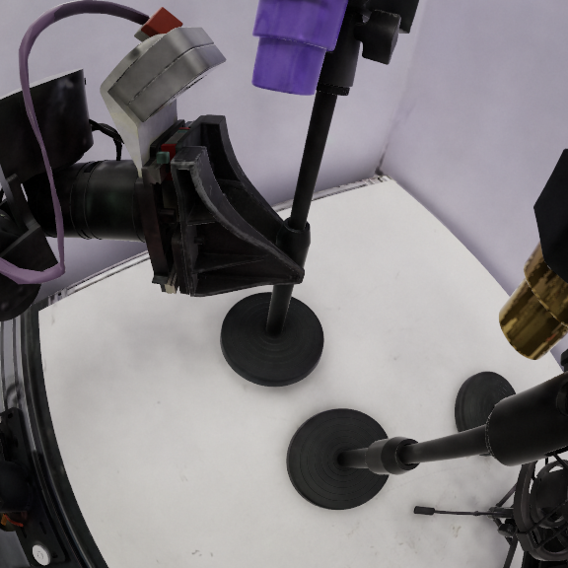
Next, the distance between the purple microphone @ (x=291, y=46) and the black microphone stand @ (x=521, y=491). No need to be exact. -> 24 centimetres
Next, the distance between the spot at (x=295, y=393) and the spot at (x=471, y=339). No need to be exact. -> 27 centimetres
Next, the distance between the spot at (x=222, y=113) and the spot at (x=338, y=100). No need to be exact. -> 20 centimetres
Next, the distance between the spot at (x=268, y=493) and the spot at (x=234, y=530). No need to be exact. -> 5 centimetres
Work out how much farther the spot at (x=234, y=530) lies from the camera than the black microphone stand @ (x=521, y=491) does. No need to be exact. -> About 11 centimetres further away.
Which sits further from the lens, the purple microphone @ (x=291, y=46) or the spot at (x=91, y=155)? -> The spot at (x=91, y=155) is the farther one.
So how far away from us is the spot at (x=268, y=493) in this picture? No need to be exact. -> Roughly 23 centimetres.
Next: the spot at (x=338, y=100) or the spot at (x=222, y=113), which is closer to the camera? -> The spot at (x=222, y=113) is nearer.
